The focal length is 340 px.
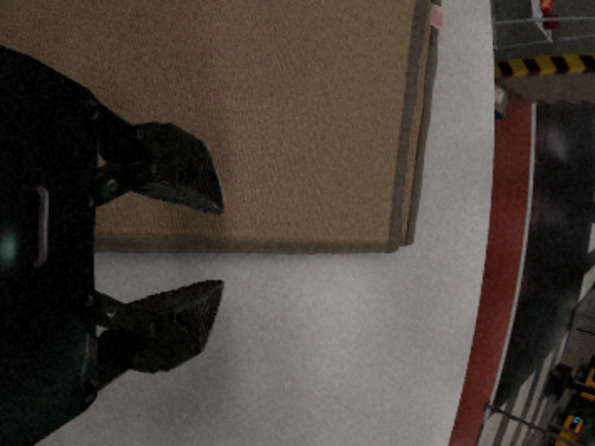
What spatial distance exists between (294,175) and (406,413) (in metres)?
0.373

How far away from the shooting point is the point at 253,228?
9.90 inches

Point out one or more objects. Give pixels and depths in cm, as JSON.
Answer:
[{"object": "rolling cart", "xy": [533, 5], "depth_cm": 120.0}]

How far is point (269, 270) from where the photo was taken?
275 millimetres

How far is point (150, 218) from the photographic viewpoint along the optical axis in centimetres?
21.4

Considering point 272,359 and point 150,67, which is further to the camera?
point 272,359

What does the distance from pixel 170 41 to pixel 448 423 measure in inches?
26.29

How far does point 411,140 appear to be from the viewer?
1.104ft

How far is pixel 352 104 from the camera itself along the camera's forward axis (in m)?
0.286

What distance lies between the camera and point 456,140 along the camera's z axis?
15.21 inches

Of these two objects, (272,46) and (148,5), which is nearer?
(148,5)

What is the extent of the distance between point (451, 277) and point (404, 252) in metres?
0.113

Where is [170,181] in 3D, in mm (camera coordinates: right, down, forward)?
(-52, -17, 133)

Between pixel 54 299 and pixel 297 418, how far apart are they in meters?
0.312

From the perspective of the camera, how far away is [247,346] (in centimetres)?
27.2

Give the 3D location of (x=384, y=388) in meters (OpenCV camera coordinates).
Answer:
(0.103, 0.203, 0.378)

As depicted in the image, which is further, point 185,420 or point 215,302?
point 185,420

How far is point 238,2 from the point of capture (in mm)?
217
